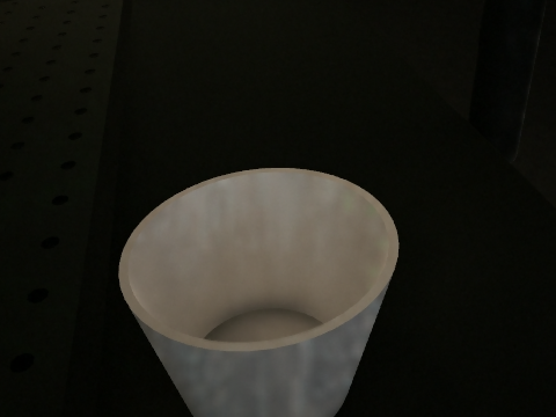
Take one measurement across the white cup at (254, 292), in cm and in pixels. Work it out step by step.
True size ≈ 5.3 cm
Edge pixels: (121, 292), (385, 292)
Apparent size = 385 − 121 = 264 px
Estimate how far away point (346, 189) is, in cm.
13.7
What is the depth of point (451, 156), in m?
0.223
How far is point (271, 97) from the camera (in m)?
0.285
